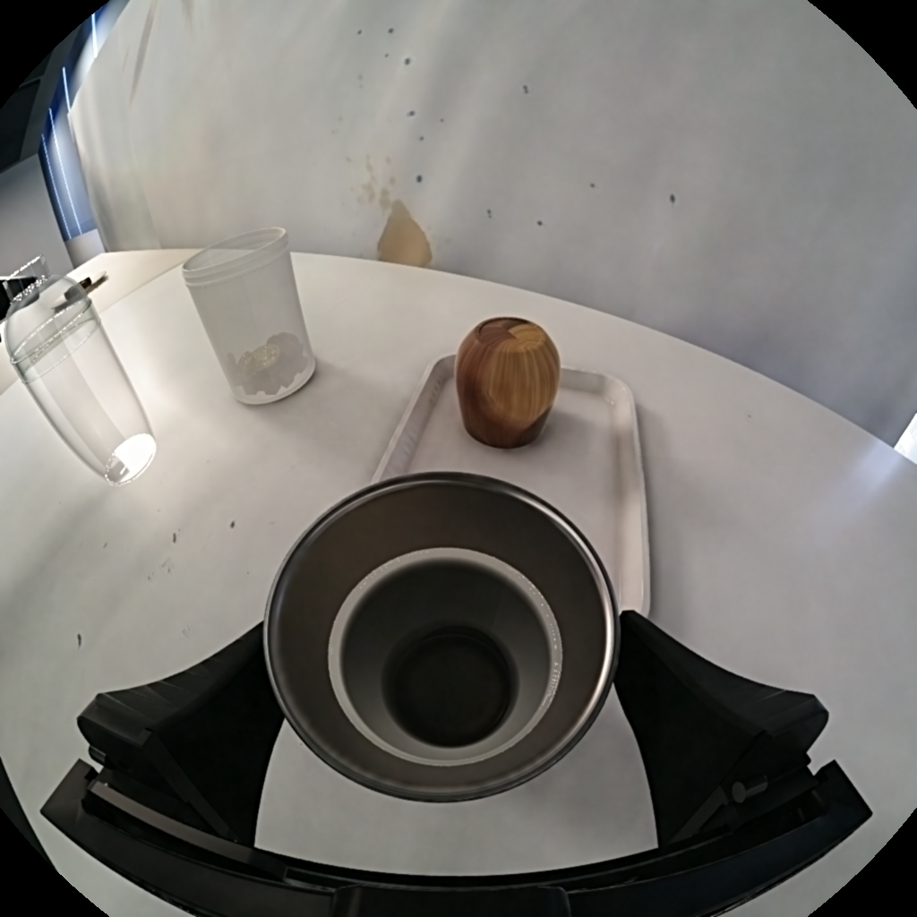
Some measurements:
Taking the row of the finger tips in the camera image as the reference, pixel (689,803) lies below it.
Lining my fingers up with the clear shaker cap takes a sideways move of 0.29 m to the left.
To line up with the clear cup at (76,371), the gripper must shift left.
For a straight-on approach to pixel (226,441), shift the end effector 0.20 m to the left and 0.02 m up.
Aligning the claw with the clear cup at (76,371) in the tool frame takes 0.28 m to the left and 0.10 m up.
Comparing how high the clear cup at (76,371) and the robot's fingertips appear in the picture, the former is higher.
